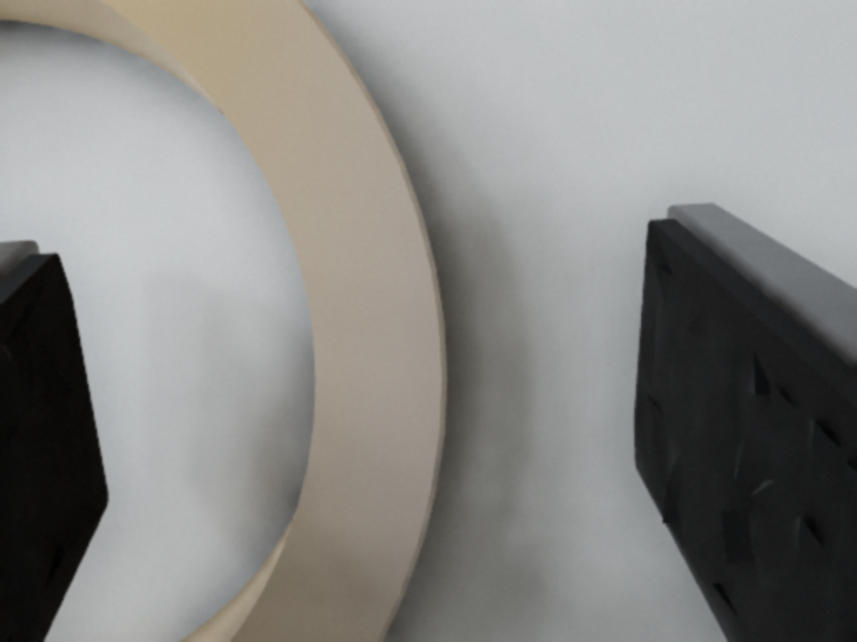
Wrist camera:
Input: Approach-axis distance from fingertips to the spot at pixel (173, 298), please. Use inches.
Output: Approx. 1.0 in.
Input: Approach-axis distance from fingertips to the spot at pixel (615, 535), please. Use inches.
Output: Approx. 0.6 in.
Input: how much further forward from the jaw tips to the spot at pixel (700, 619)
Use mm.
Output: Looks like 11 mm.
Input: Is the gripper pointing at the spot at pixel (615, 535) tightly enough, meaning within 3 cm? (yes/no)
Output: no
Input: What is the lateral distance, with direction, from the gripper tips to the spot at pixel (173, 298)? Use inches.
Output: Looks like 0.9 in to the left.
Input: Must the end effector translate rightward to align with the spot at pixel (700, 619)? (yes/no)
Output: yes
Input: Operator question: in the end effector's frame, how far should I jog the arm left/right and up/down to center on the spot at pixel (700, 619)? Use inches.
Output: It's 1.5 in to the right and 1.5 in down.
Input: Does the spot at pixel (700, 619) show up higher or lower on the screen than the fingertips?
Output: The spot at pixel (700, 619) is lower in the shot.
